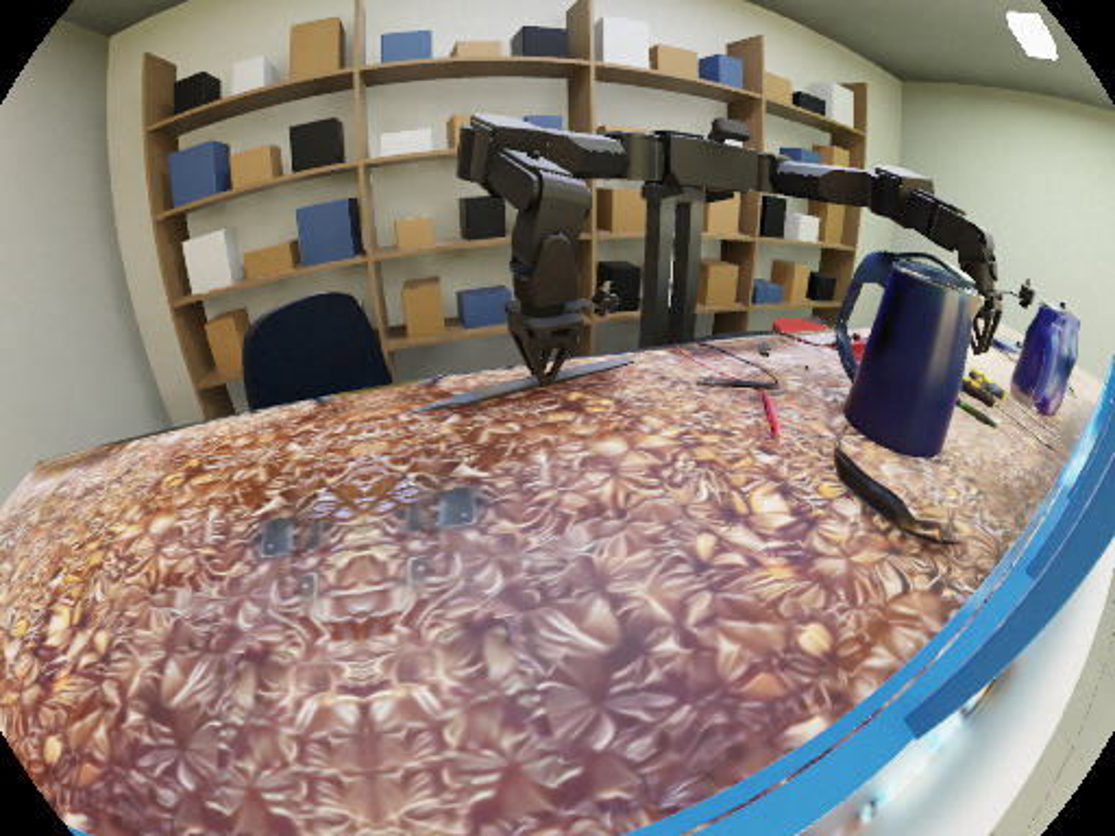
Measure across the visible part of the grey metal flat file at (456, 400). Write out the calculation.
True span: about 16.7 cm
Endpoints: (412, 412), (537, 381)
Span in the image = sqrt((537 - 412)^2 + (412 - 381)^2) = 129 px
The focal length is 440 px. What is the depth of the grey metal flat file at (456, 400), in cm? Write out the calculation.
Distance from the camera = focal length * true span / span in the image = 440 * 16.7 / 129 = 57.0 cm
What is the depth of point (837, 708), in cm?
20.1
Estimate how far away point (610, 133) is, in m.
0.754
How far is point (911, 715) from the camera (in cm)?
14.5
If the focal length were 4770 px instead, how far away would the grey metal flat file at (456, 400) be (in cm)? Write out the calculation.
Distance from the camera = focal length * true span / span in the image = 4770 * 16.7 / 129 = 617.5 cm
